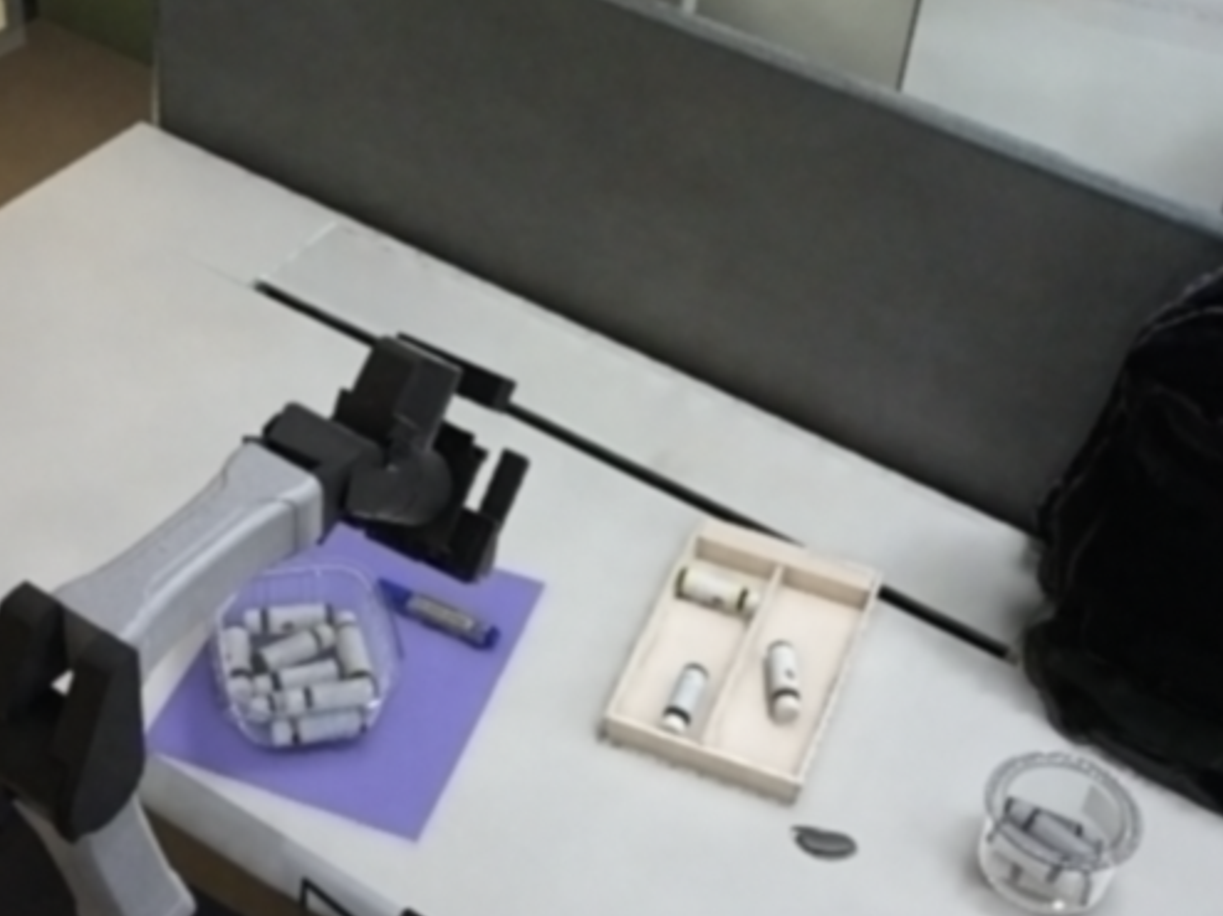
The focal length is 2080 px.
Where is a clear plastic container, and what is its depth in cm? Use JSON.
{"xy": [295, 649], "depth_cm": 179.4}
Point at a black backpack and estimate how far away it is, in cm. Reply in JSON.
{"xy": [1214, 464], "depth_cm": 173.3}
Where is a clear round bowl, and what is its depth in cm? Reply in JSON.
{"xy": [1006, 867], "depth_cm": 170.9}
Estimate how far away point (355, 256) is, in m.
2.360
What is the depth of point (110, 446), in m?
2.080
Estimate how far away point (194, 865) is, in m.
2.565
